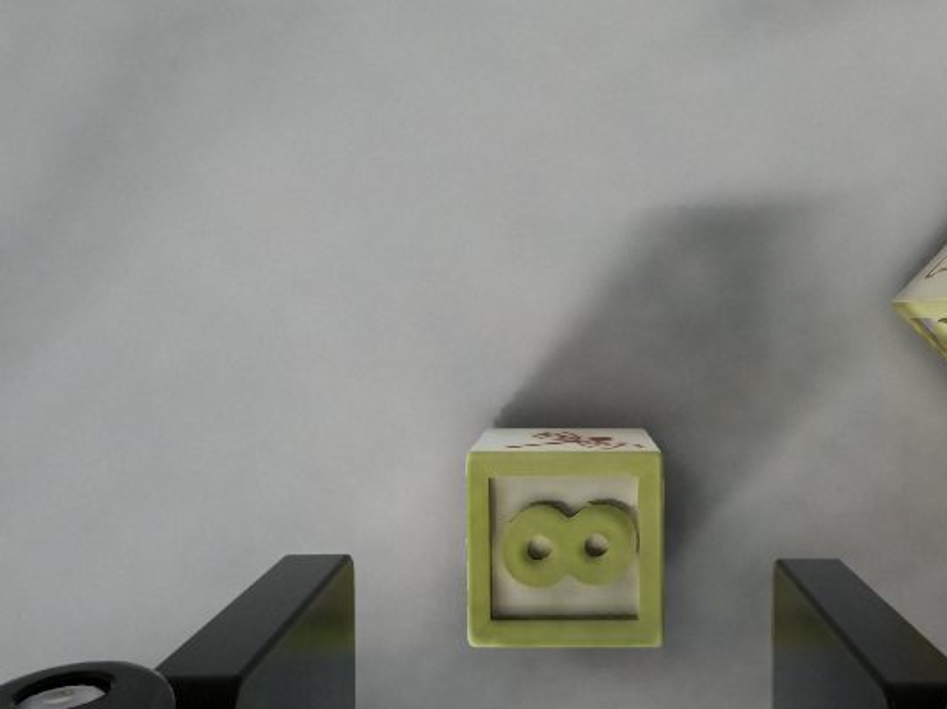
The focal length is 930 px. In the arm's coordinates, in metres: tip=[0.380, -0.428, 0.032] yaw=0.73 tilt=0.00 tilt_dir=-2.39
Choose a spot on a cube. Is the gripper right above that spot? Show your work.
Cube: pixel (596, 494)
Where the gripper would land: (563, 561)
Error right in the picture ≈ 0.005 m
Error up in the picture ≈ 0.010 m
Picture right, in the arm's axes = (cos(yaw), sin(yaw)) = (cos(0.73), sin(0.73)) = (0.745, 0.667)
Picture up, in the arm's axes = (-sin(yaw), cos(yaw)) = (-0.667, 0.745)
Move = error right × picture right + error up × picture up = 0.005 × (0.745, 0.667) + 0.010 × (-0.667, 0.745) = (-0.003, 0.011) m
New position = tip + move = (0.380, -0.428) + (-0.003, 0.011) = (0.377, -0.417) m
Length of the move = √((-0.003)² + 0.011²) = 0.011 m
Lined up (within 0.02 m)? 0.011 < 0.02, so yes
